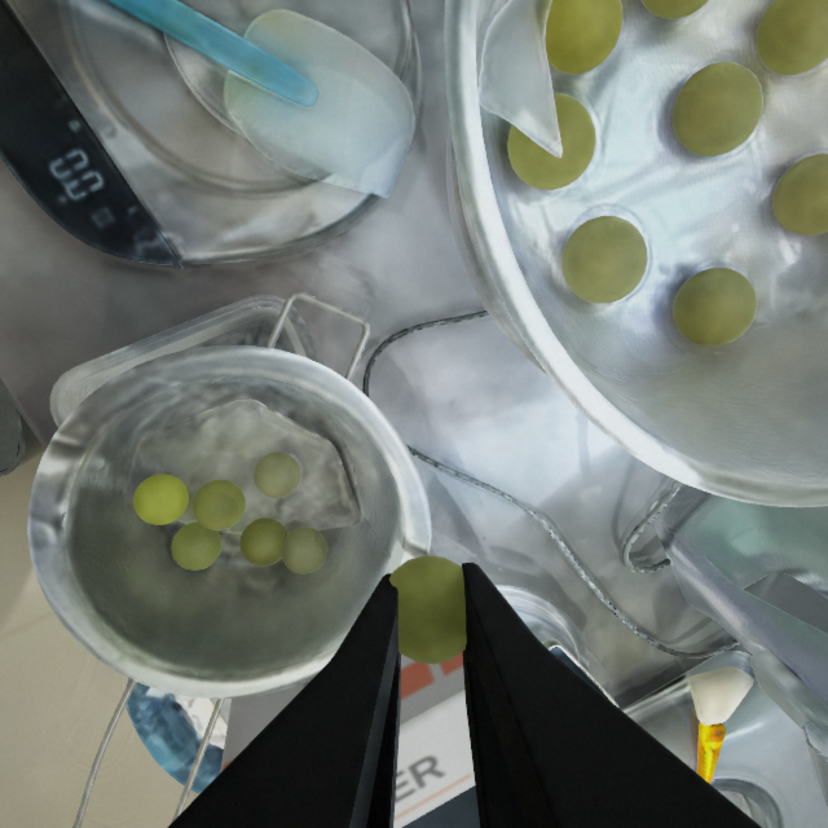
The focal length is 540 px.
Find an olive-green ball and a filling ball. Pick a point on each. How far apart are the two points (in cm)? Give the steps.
Olive-green ball: at (619, 261), depth ~ 22.0 cm
Filling ball: at (432, 590), depth ~ 9.8 cm
Offset across the image ~ 12.2 cm
Depth offset = 22.0 - 9.8 = 12.2 cm
Total distance = sqrt(offset across the image**2 + depth offset**2) = sqrt(12.2**2 + 12.2**2) = 17.3 cm
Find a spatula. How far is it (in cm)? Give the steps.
Pixel: (357, 123)
Edges: (233, 118), (302, 15)
Span in pixels = sqrt((302 - 233)**2 + (118 - 15)**2) = 124 px
Real span ~ 5.2 cm
Depth = focal length * real span / span in pixels = 540 * 5.2 / 124 = 22.6 cm
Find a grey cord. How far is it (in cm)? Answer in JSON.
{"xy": [454, 472], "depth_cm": 32.2}
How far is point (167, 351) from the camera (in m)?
0.256
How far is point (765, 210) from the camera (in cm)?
26.6
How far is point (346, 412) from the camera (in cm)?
18.6
